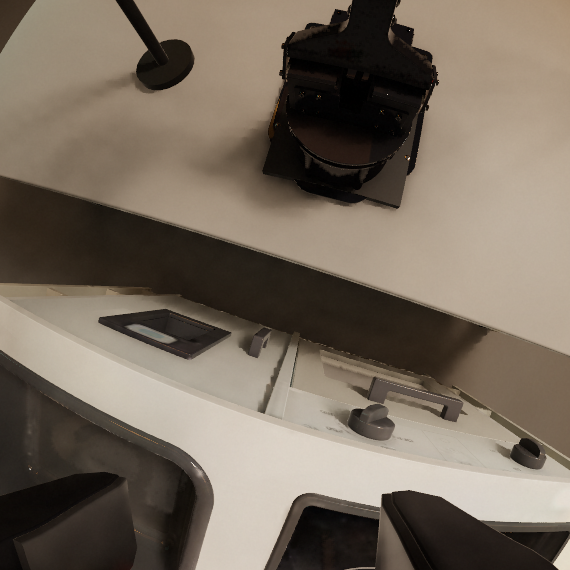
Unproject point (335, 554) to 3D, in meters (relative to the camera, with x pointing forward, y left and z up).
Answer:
(0.193, -0.034, -0.194)

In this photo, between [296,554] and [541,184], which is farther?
[541,184]

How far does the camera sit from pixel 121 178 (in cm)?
33.6

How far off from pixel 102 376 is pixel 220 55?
35.1 centimetres

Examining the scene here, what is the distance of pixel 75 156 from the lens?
34.2cm

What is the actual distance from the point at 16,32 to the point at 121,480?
0.732 meters

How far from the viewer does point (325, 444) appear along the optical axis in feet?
0.656

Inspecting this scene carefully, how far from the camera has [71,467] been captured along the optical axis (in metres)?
0.274

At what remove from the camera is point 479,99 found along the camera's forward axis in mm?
312

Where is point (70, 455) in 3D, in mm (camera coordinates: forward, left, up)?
(275, 221, -170)

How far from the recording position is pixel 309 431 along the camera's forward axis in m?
0.207

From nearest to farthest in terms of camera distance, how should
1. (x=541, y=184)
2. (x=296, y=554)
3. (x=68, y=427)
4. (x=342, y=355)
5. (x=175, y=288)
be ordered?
(x=296, y=554) → (x=68, y=427) → (x=541, y=184) → (x=342, y=355) → (x=175, y=288)

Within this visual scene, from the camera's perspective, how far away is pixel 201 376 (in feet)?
0.902

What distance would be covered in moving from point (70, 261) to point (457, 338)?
39.19 inches

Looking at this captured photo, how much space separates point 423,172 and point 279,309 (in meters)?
0.498

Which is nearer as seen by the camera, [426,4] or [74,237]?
[426,4]

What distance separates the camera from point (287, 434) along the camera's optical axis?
202 mm
